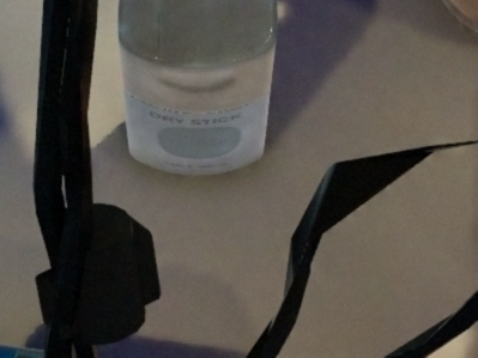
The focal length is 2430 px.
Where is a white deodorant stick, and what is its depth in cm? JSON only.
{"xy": [235, 129], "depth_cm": 74.7}
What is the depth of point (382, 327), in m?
0.78
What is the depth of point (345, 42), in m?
0.81
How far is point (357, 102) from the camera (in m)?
0.80
